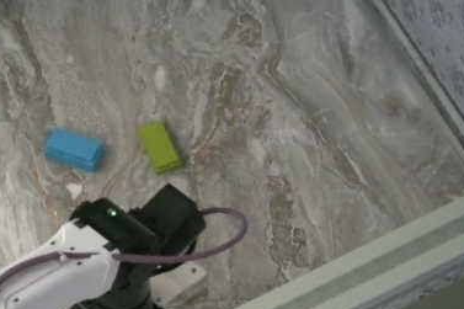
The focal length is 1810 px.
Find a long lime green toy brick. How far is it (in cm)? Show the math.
Pixel: (150, 137)
Edge pixels: (149, 124), (170, 171)
Apparent size = √((170 − 149)² + (171 − 124)²) = 51 px
Real size ≈ 6.3 cm
Distance = focal length × real size ÷ apparent size = 1810 × 6.3 ÷ 51 = 223.6 cm
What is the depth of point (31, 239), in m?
2.108
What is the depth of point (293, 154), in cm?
212.0
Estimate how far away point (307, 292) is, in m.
0.955
